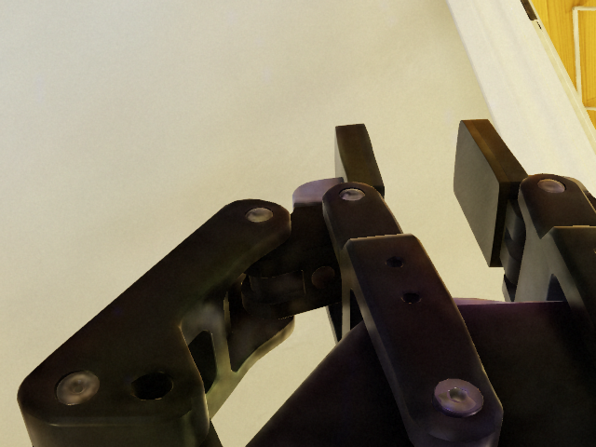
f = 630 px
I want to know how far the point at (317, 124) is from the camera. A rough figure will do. Estimated at 66 centimetres.
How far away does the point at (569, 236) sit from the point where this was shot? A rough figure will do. Close to 10 centimetres.
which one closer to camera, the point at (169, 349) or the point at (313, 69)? The point at (169, 349), by the look of it.
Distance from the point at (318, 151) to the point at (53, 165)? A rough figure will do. 37 centimetres
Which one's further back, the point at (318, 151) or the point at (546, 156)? It would be the point at (318, 151).
